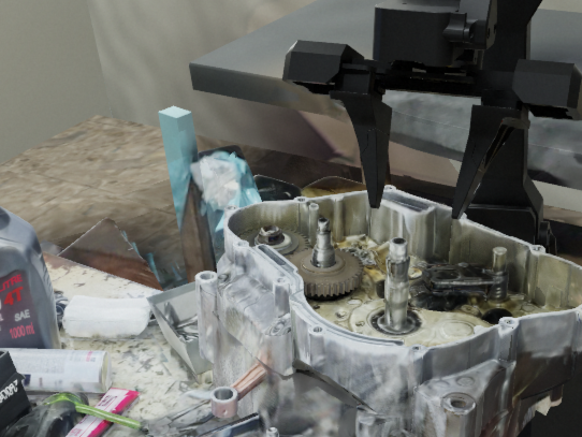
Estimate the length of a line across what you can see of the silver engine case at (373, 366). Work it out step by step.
Actual size ≈ 27.1 cm
Edges: (196, 309), (531, 418)
Size in pixels = √((531 − 196)² + (418 − 309)²) = 352 px
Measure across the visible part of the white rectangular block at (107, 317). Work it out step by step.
Actual size ≈ 9.2 cm
Edges: (63, 315), (149, 319)
Size in pixels = √((149 − 63)² + (319 − 315)²) = 86 px
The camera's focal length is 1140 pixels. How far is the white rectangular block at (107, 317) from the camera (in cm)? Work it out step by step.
Depth = focal length × actual size ÷ size in pixels = 1140 × 9.2 ÷ 86 = 122.0 cm
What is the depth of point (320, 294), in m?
0.831
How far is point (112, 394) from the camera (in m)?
1.096
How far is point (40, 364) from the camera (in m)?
1.100
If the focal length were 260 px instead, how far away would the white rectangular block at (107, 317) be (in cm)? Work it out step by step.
Depth = focal length × actual size ÷ size in pixels = 260 × 9.2 ÷ 86 = 27.8 cm
